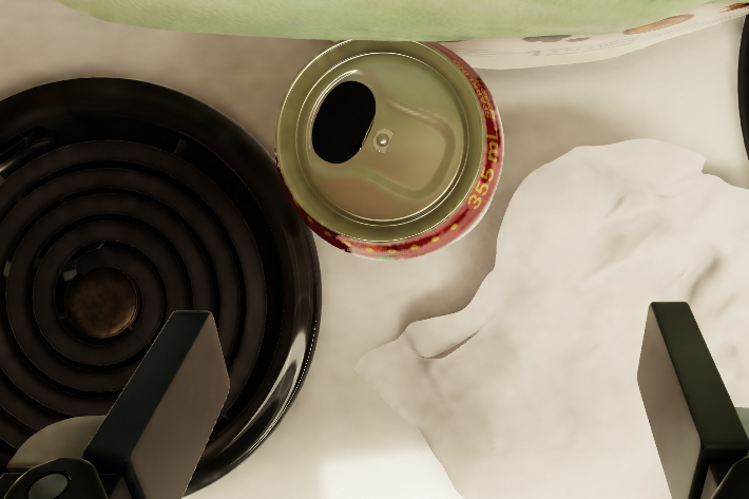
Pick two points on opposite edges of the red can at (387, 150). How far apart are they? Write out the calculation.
True size ≈ 6.2 cm
Edge pixels: (275, 150), (503, 150)
Size in pixels = 503 − 275 = 228 px
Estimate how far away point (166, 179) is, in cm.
29.4
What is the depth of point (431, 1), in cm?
12.4
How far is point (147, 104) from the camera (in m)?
0.292
